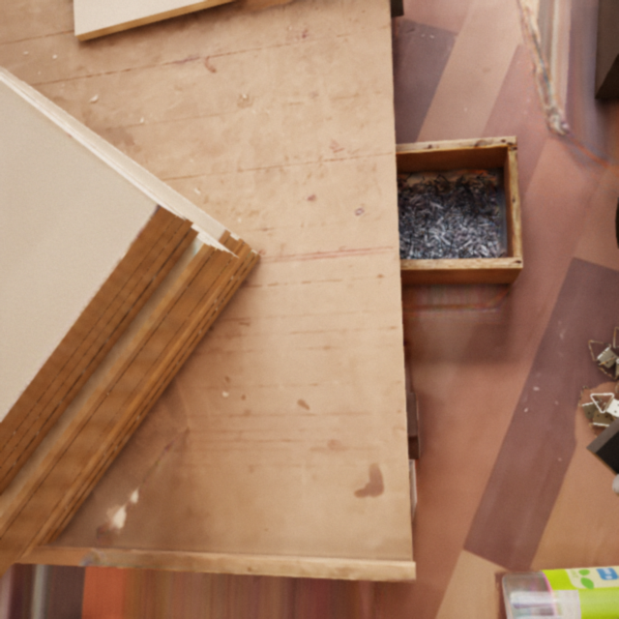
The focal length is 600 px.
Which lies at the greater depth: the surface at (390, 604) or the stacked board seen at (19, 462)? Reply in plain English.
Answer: In terms of distance to the camera, between the surface at (390, 604) and the stacked board seen at (19, 462) the larger belongs to the surface at (390, 604).
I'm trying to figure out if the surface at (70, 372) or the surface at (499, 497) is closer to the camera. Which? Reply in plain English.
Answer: Comparing the surface at (70, 372) with the surface at (499, 497), the nearer to the camera is the surface at (70, 372).
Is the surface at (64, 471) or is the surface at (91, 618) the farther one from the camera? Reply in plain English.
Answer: Between the surface at (64, 471) and the surface at (91, 618), the object deeper in the scene is the surface at (91, 618).
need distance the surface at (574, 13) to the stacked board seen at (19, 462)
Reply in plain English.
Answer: Going straight from the surface at (574, 13) to the stacked board seen at (19, 462) covers 655 millimeters.
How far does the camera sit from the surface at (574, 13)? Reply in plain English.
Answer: The surface at (574, 13) appears at a camera distance of 623 millimeters.
